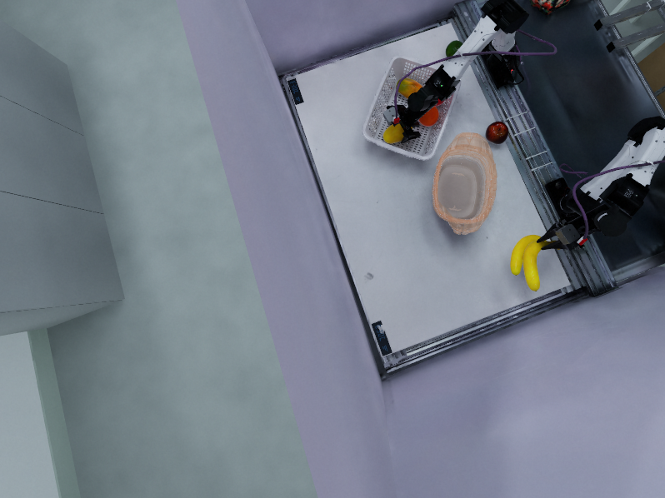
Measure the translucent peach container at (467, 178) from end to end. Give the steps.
True span ≈ 34.2 cm
Opposite edges: (458, 234), (471, 132)
Span in pixels = √((471 - 458)² + (234 - 132)²) = 103 px
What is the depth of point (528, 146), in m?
1.290
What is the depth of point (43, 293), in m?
1.512
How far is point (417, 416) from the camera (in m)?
0.839
